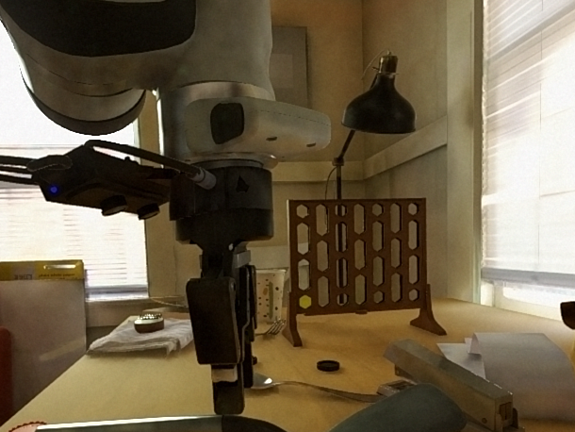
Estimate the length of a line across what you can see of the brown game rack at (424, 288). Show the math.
Real span ~ 25.9 cm
Edge pixels: (289, 273), (426, 262)
Span in the image = sqrt((426 - 289)**2 + (273 - 262)**2) = 137 px
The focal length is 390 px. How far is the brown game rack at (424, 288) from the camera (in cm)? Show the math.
Depth = focal length * real span / span in the image = 390 * 25.9 / 137 = 73.7 cm
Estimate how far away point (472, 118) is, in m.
1.05
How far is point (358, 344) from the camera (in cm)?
64.5
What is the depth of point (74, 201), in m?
0.25
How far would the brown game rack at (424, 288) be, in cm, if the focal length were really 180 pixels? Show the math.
Depth = focal length * real span / span in the image = 180 * 25.9 / 137 = 34.0 cm
